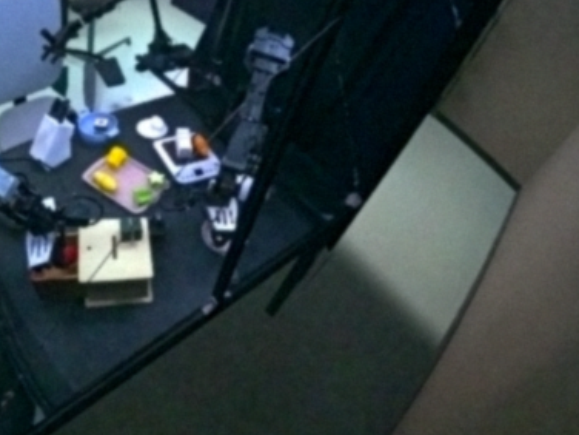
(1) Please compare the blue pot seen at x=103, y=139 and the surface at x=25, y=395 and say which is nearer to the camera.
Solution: the surface at x=25, y=395
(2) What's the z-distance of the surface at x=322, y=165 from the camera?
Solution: 1.242 m
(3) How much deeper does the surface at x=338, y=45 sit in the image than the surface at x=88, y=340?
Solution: 0.448 m
